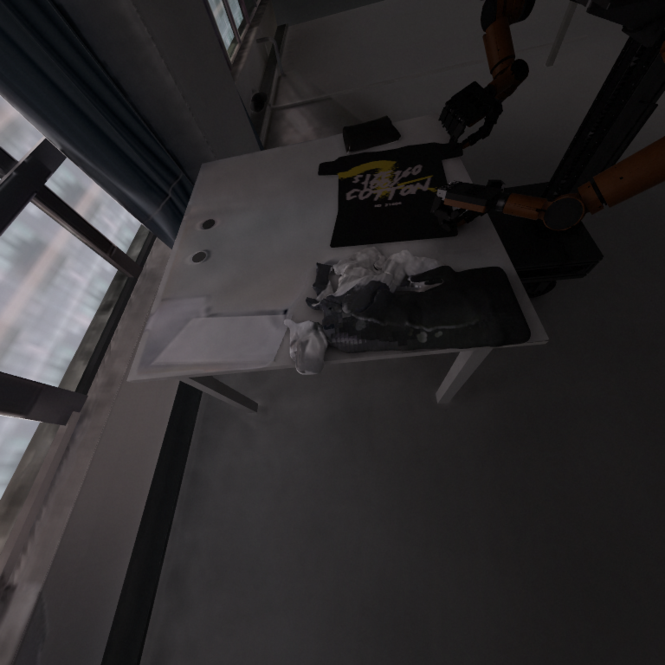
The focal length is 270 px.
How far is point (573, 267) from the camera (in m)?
1.232
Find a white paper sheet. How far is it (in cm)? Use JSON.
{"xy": [241, 341], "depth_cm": 83.0}
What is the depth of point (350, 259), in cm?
90.1
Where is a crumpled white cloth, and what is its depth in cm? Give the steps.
Location: (310, 335)
Endpoints: (290, 348), (327, 341)
Apparent size = √((327 − 290)² + (348 − 341)²) = 38 px
Actual size ≈ 10.6 cm
Distance = focal length × actual size ÷ apparent size = 270 × 10.6 ÷ 38 = 75.3 cm
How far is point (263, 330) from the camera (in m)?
0.836
